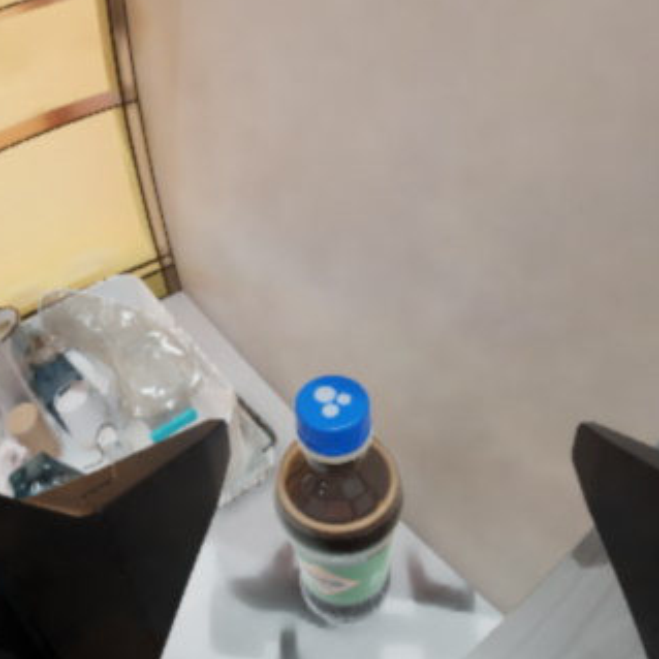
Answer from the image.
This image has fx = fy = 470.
Which of these two is further from the camera: the spot at pixel <484, 106>, the spot at pixel <335, 279>?
Answer:
the spot at pixel <335, 279>
Which of these two is further from the camera: the cola bottle near <343, 536>, the clear plastic bag near <155, 389>?
Answer:
the clear plastic bag
Which of these two is further from the camera: the clear cylindrical container near <29, 426>, the spot at pixel <358, 52>?
Answer:
the clear cylindrical container near <29, 426>
Which of these two is further from the camera: the spot at pixel <540, 622>, the spot at pixel <193, 34>?
Answer:
the spot at pixel <540, 622>
Which of these two is further from the camera: the spot at pixel <329, 579>, the spot at pixel <306, 265>?
Answer:
the spot at pixel <306, 265>
What's the length of the vector from the cola bottle near <343, 536> to the clear cylindrical container near <29, 426>, in inches?
Answer:
14.0 inches
